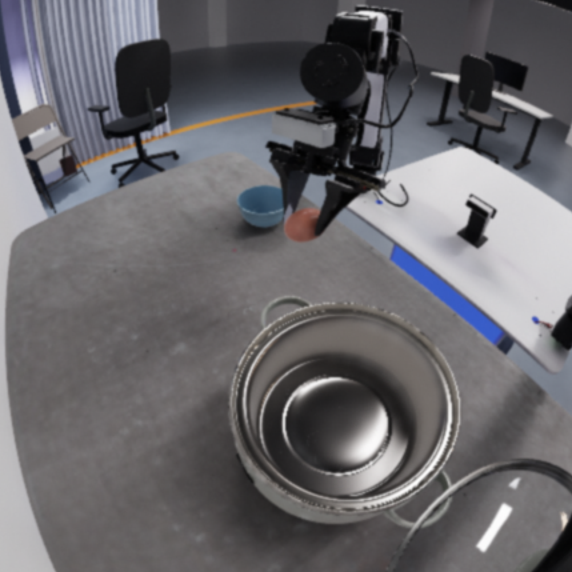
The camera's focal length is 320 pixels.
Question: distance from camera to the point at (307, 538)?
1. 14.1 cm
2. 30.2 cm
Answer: 2

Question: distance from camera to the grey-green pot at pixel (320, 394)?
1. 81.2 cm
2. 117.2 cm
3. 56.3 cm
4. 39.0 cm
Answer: 4

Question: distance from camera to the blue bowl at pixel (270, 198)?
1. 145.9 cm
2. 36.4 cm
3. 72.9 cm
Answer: 3

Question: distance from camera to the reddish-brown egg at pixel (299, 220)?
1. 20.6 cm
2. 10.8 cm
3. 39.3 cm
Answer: 3

